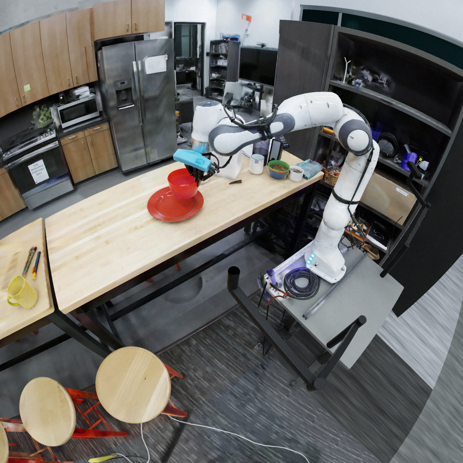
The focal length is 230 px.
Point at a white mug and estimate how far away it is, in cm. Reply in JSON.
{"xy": [258, 165], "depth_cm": 119.2}
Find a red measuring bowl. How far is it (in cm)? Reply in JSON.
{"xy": [182, 179], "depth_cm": 100.0}
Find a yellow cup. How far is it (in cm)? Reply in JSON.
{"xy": [15, 291], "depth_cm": 58.9}
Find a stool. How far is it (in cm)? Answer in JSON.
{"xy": [128, 386], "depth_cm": 73.2}
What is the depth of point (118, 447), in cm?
89.6
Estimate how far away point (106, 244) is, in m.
0.853
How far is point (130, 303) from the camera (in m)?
1.681
